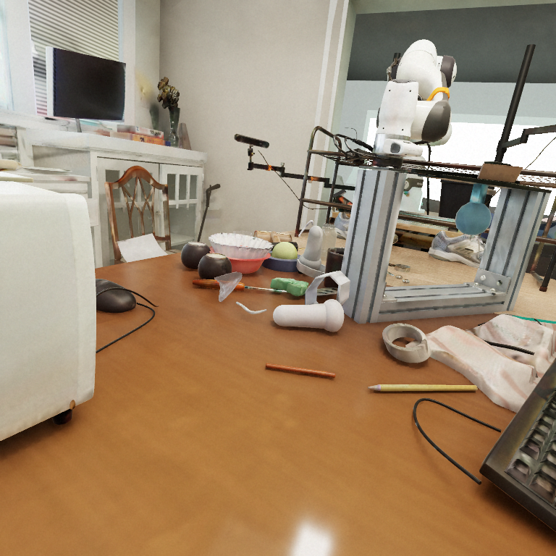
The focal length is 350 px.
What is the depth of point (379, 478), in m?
0.31
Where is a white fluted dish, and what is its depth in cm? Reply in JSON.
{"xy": [218, 241], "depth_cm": 88.1}
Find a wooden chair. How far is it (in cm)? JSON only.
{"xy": [125, 177], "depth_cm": 193.4}
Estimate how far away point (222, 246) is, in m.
0.79
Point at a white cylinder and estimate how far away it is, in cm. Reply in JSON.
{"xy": [301, 313], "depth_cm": 56.6}
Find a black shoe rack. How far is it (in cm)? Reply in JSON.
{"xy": [339, 158], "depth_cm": 136.9}
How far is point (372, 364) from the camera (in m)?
0.49
